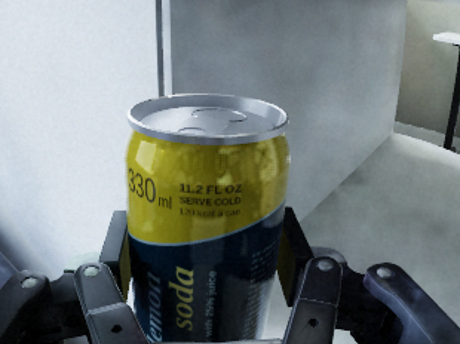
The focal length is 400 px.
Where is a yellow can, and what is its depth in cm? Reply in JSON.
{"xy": [232, 211], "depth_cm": 11.5}
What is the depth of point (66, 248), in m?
0.379
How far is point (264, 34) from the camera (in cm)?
26.3
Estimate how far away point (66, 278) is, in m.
0.120
